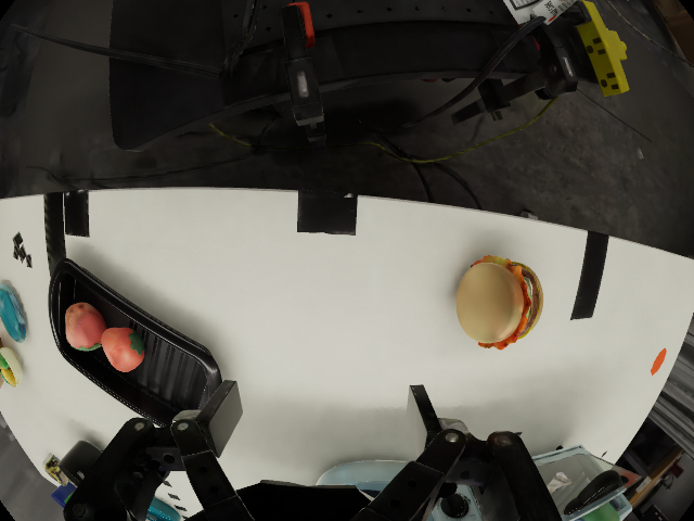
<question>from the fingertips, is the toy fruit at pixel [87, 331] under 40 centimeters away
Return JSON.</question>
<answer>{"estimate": true}</answer>
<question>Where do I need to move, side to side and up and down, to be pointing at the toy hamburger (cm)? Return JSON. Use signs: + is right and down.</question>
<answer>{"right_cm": 12.7, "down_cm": -2.4}</answer>
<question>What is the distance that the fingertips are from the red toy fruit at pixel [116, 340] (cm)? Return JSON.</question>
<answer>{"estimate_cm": 23.8}</answer>
